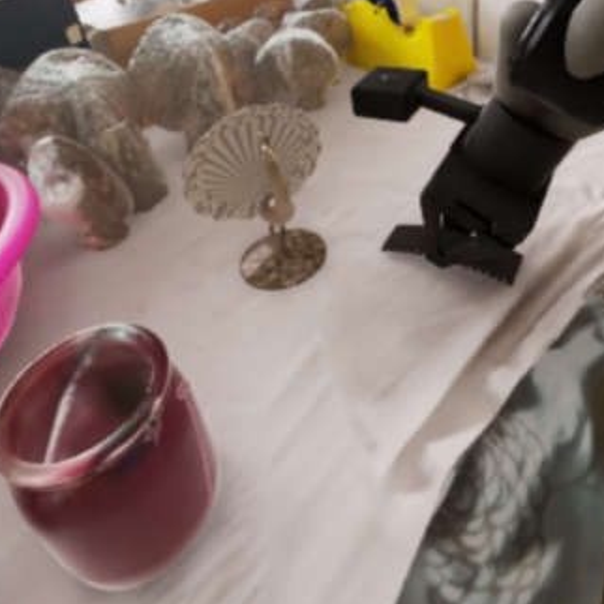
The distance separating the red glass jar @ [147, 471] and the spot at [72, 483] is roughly 1.1 in.
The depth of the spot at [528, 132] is 10.4 in.
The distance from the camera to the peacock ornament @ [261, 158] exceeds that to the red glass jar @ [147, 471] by 5.3 in.
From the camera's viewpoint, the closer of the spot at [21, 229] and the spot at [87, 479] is the spot at [87, 479].
